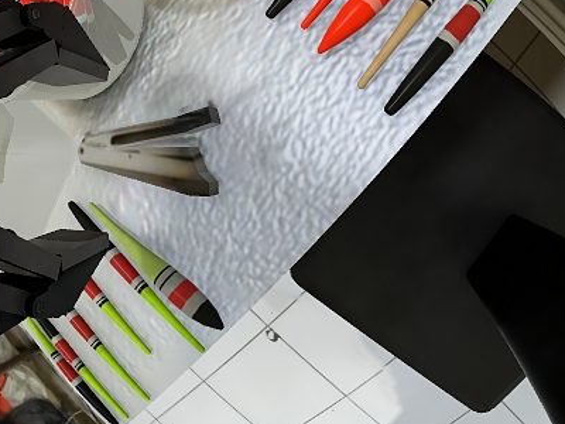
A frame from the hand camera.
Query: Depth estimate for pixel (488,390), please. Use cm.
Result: It's 64.3cm away.
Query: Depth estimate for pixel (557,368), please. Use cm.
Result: It's 26.6cm away.
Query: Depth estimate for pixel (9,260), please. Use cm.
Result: It's 8.6cm away.
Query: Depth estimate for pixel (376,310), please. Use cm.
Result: It's 68.0cm away.
